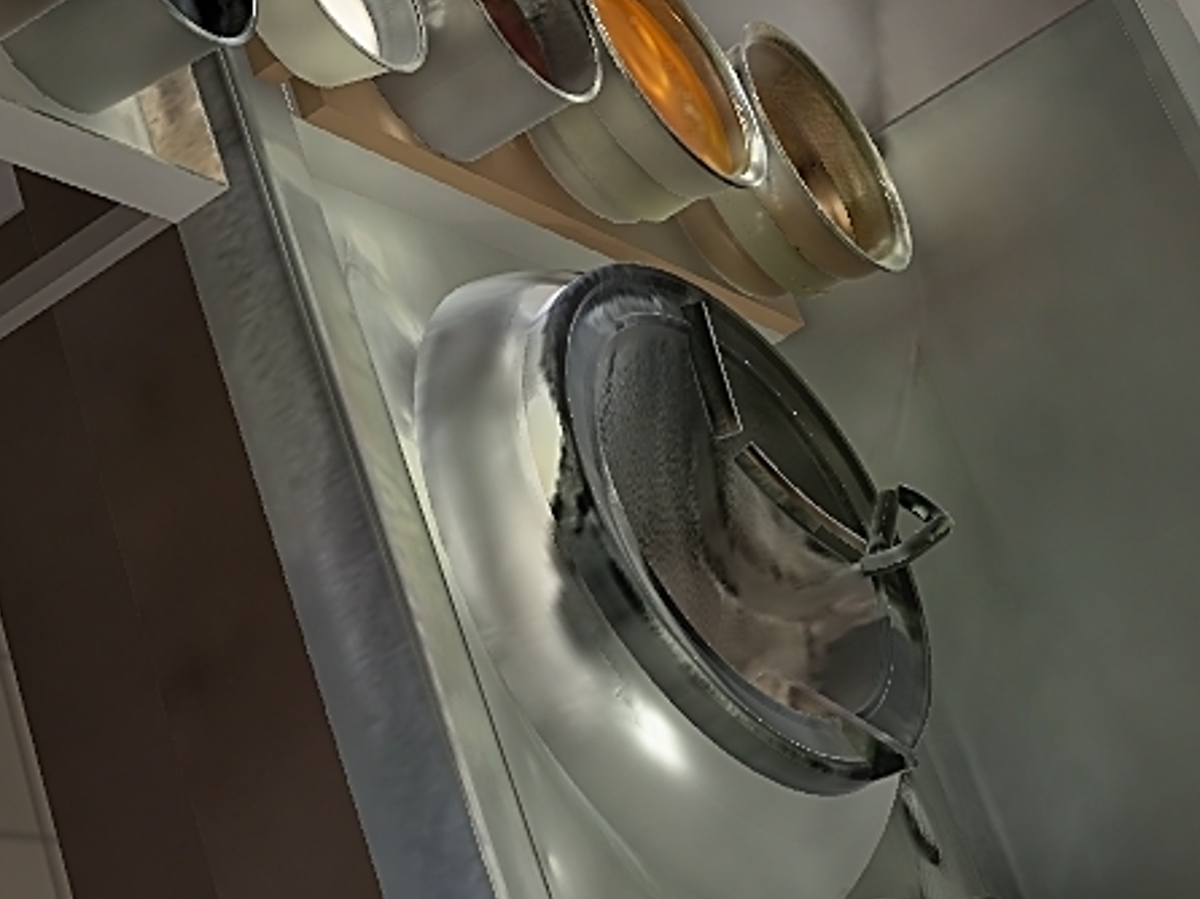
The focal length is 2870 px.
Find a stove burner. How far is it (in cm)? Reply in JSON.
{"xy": [711, 655], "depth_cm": 223.5}
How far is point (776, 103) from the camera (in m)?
2.897
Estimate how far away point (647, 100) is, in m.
2.449
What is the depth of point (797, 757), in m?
2.242
